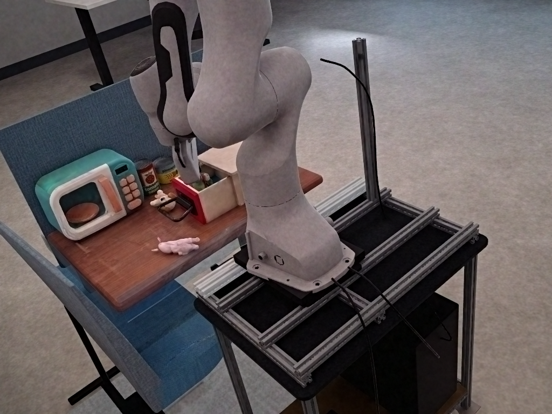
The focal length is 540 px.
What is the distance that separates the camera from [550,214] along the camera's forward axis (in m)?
2.101

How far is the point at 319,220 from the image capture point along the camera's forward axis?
3.317ft

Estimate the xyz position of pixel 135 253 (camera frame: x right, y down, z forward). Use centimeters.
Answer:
(-31.6, 10.5, 121.3)

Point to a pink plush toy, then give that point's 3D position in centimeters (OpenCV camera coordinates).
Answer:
(181,246), at (-20.4, 8.6, 117.0)

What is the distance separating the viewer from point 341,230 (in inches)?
46.15

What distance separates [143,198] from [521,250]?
137.4 centimetres

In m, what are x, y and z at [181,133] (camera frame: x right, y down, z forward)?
(-0.182, -0.140, 1.036)

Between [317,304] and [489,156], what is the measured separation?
1.831 metres

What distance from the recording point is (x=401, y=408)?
126.8 centimetres

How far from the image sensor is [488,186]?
2320 mm

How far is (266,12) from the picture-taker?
81.4cm

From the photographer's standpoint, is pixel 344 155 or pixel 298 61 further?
pixel 344 155

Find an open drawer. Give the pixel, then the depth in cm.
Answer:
(200, 205), 123.3 cm

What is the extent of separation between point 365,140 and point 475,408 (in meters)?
0.783

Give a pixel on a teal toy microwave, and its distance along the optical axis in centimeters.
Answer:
(86, 200), 127.2 centimeters

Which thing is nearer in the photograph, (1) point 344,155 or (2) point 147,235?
(2) point 147,235

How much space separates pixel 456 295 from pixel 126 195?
115.4cm

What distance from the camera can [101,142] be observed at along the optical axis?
53.73 inches

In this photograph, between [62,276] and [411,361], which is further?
[411,361]

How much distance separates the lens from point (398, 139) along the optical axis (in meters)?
2.800
